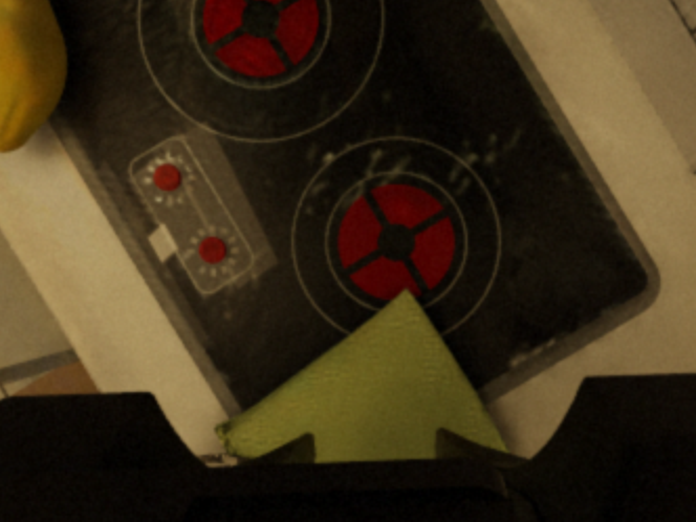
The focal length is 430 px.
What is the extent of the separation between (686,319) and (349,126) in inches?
6.76

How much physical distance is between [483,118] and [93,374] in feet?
0.68

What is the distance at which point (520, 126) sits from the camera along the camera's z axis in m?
0.18

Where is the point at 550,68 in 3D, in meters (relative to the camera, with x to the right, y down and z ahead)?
(0.092, -0.086, 0.183)

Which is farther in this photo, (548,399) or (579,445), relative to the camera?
(548,399)

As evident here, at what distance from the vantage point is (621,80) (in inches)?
7.09

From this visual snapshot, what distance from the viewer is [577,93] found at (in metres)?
0.18

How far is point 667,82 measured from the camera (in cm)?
16.5

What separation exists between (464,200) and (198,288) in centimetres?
12.3

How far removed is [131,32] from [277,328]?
0.475 ft

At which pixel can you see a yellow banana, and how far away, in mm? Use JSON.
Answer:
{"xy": [17, 107], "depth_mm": 182}

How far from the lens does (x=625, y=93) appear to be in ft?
0.59

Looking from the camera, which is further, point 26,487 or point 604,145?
point 604,145

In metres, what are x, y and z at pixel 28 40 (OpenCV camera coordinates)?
(-0.121, -0.085, 0.177)

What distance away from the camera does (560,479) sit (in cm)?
5.8

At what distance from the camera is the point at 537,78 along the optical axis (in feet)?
0.59

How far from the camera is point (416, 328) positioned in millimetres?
178
